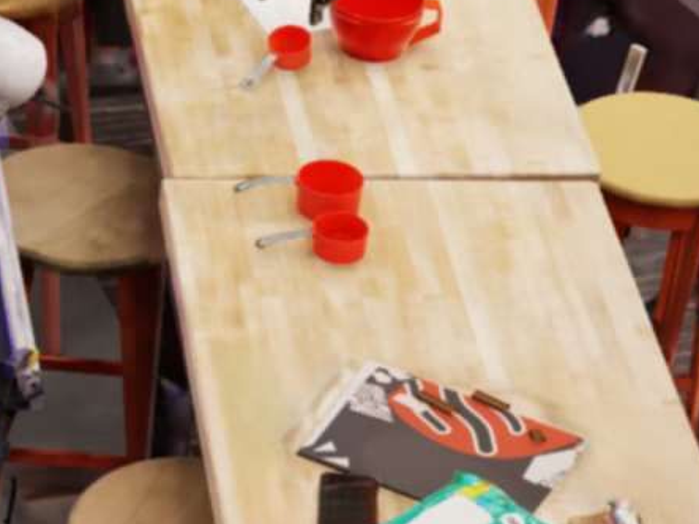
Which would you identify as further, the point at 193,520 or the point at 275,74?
the point at 275,74

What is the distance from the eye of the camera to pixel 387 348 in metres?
4.148

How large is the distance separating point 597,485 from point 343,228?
0.573 metres

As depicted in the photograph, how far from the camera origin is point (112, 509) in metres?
4.320

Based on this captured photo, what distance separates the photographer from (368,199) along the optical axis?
442.2 cm

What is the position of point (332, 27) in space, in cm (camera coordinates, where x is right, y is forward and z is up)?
(-2.5, 471.6, 33.2)

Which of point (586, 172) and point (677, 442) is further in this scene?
point (586, 172)

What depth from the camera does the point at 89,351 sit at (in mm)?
5703

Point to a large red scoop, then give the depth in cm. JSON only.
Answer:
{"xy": [319, 193], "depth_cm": 441.7}

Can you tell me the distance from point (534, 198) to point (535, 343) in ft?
1.099

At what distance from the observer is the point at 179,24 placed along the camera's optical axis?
186.96 inches

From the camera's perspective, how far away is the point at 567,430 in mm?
4045

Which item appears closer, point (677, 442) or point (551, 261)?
point (677, 442)

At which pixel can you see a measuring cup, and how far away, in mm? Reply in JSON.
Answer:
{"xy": [289, 41], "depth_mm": 4707}

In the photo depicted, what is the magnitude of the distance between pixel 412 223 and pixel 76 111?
1.498m

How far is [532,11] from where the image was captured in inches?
192.11

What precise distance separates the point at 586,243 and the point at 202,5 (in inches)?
29.59

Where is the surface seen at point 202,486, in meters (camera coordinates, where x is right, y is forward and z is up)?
(-0.193, 4.376, -0.296)

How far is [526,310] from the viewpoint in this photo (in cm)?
424.7

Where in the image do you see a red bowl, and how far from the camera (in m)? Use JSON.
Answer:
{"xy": [376, 16], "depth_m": 4.785}
